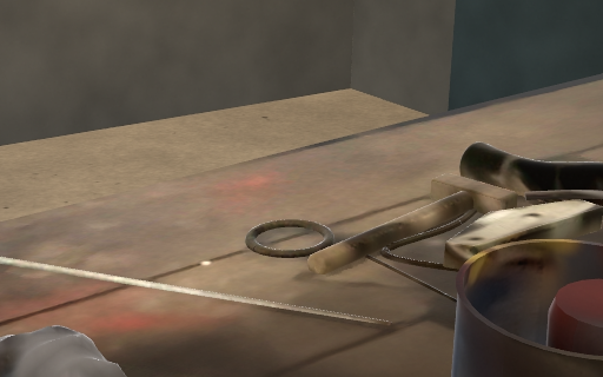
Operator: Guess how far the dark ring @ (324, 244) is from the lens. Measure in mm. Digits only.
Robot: 767
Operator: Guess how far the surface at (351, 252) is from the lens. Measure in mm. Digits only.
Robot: 743
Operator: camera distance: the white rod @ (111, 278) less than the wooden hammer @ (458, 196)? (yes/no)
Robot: Yes.
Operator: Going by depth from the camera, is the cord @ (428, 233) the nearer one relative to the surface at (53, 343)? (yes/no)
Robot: No.
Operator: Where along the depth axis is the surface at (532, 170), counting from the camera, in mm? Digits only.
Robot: 844
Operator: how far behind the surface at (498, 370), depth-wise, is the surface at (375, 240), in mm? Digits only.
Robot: 358
